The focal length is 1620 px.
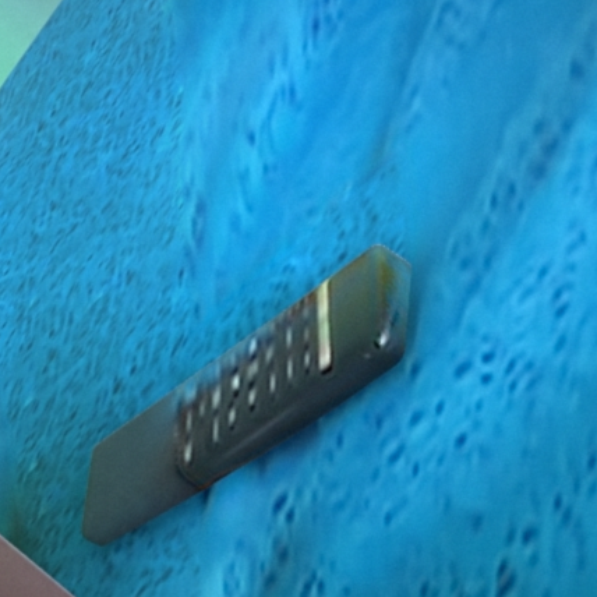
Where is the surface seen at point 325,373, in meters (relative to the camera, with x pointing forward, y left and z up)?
(0.501, -0.008, -0.023)

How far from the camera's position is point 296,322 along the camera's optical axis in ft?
1.73

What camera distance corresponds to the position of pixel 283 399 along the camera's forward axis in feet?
1.69

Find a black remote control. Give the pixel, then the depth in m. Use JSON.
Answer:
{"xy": [165, 438], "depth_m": 0.568}

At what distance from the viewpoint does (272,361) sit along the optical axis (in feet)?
1.74

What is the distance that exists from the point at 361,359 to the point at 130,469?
127 mm

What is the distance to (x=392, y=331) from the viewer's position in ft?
1.61

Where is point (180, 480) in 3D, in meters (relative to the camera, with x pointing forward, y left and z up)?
(0.554, 0.040, -0.062)

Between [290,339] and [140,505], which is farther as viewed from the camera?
[140,505]

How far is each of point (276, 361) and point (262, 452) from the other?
32 millimetres

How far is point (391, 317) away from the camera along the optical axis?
0.49 m

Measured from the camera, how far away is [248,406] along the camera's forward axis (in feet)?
1.74

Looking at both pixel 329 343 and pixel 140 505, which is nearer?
pixel 329 343

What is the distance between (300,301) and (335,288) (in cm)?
1.9

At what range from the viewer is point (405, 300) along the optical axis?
50.4 centimetres

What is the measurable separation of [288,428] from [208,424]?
35 mm

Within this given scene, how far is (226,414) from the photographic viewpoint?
53.9 centimetres

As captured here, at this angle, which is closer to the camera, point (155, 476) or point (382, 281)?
point (382, 281)
